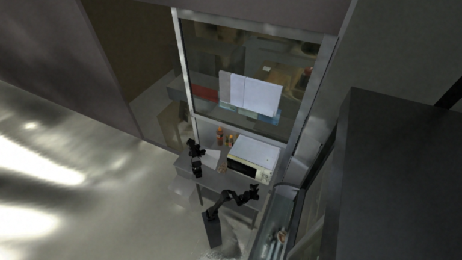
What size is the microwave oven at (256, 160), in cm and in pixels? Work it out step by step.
Real size ≈ 46.3 cm
Edges: (230, 150), (274, 167)
Apparent size = √((274 − 230)² + (167 − 150)²) = 47 px
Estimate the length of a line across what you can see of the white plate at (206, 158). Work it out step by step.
Real size ≈ 19.3 cm
Edges: (201, 157), (217, 165)
Apparent size = √((217 − 201)² + (165 − 157)²) = 18 px
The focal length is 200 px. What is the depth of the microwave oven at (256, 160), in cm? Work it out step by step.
Depth = focal length × real size / apparent size = 200 × 46.3 / 47 = 197.0 cm
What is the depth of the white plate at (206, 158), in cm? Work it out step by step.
Depth = focal length × real size / apparent size = 200 × 19.3 / 18 = 214.4 cm
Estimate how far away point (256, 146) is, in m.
2.06
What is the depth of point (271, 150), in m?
2.03
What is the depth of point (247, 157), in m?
1.96
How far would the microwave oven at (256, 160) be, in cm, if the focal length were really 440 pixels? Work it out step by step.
Depth = focal length × real size / apparent size = 440 × 46.3 / 47 = 433.4 cm
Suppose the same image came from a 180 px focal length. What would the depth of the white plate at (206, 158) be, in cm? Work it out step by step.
Depth = focal length × real size / apparent size = 180 × 19.3 / 18 = 193.0 cm
